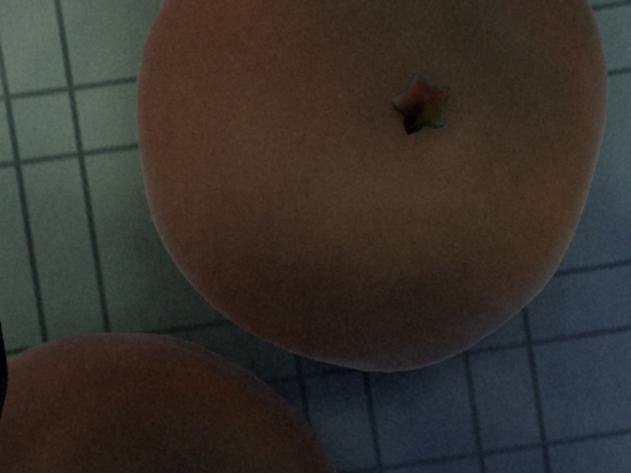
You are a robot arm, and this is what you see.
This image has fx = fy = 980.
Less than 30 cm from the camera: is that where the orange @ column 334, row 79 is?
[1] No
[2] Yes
2
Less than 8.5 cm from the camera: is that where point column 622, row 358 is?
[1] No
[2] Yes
1
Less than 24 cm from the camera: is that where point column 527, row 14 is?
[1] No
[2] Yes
2
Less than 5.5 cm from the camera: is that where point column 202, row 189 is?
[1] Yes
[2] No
2
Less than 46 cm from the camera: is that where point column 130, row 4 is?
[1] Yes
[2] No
1
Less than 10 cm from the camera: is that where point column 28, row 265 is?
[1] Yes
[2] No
2
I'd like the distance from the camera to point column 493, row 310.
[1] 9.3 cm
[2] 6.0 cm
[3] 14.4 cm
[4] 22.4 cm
3
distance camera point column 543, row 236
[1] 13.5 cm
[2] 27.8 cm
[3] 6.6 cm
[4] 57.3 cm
1
